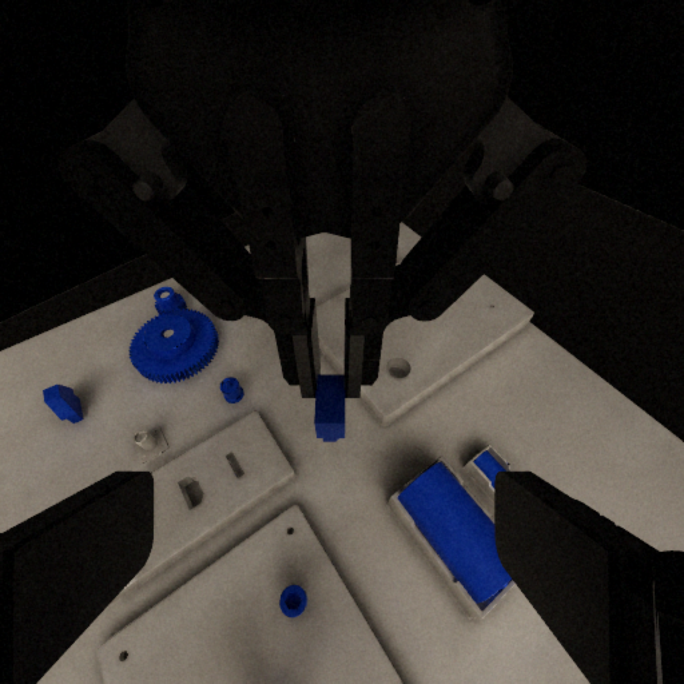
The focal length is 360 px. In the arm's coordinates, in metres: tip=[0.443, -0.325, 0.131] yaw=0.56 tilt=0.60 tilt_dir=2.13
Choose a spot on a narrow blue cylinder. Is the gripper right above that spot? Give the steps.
Narrow blue cylinder: at (490, 468)
Going straight down, the gripper lands at: (334, 552)
Offset right in the picture ≈ 0.091 m
Offset up in the picture ≈ 0.041 m
Picture right, in the arm's axes = (cos(yaw), sin(yaw)) = (cos(0.56), sin(0.56)) = (0.847, 0.531)
Picture up, in the arm's axes = (-sin(yaw), cos(yaw)) = (-0.531, 0.847)
Move = offset right · picture right + offset up · picture up = 0.091 · (0.847, 0.531) + 0.041 · (-0.531, 0.847) = (0.055, 0.083) m
New position = tip + move = (0.443, -0.325) + (0.055, 0.083) = (0.498, -0.242) m
Distance to move = √(0.055² + 0.083²) = 0.100 m
Lined up (within 0.02 m)? 0.100 ≥ 0.02, so no
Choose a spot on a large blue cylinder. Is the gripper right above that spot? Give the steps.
Large blue cylinder: at (464, 553)
Going straight down, the gripper lands at: (334, 552)
Offset right in the picture ≈ 0.063 m
Offset up in the picture ≈ -0.004 m
Picture right, in the arm's axes = (cos(yaw), sin(yaw)) = (cos(0.56), sin(0.56)) = (0.847, 0.531)
Picture up, in the arm's axes = (-sin(yaw), cos(yaw)) = (-0.531, 0.847)
Move = offset right · picture right + offset up · picture up = 0.063 · (0.847, 0.531) + (-0.004) · (-0.531, 0.847) = (0.055, 0.030) m
New position = tip + move = (0.443, -0.325) + (0.055, 0.030) = (0.498, -0.295) m
Distance to move = √(0.055² + 0.030²) = 0.063 m
Lined up (within 0.02 m)? 0.063 ≥ 0.02, so no
